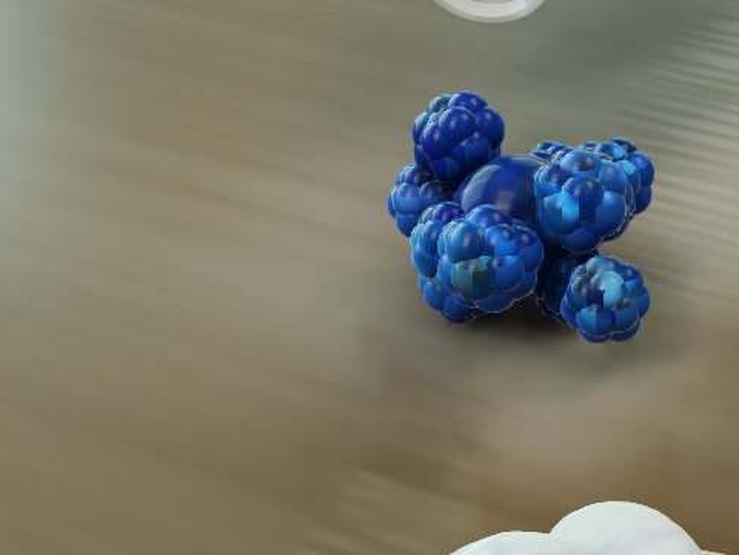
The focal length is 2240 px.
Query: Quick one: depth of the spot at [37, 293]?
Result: 438 millimetres.
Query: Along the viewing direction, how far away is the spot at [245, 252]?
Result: 445 millimetres.
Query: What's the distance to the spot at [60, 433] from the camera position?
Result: 399 millimetres.
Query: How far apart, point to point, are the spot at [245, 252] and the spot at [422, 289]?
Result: 45 millimetres.
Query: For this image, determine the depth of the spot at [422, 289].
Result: 416 millimetres.
